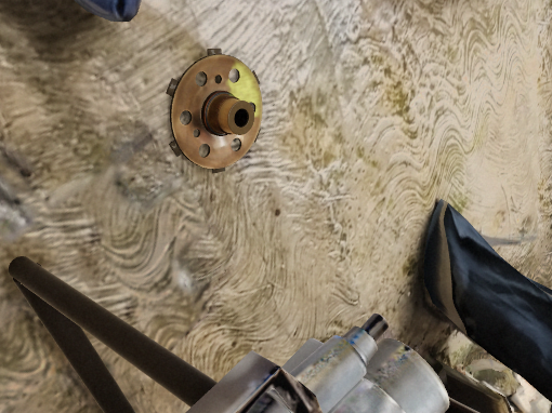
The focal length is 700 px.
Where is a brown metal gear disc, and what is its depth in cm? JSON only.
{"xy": [232, 109], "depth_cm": 55.8}
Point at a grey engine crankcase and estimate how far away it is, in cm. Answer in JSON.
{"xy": [352, 391], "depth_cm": 39.4}
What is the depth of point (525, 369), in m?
0.752
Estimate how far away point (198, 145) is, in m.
0.582
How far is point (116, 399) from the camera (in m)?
0.576
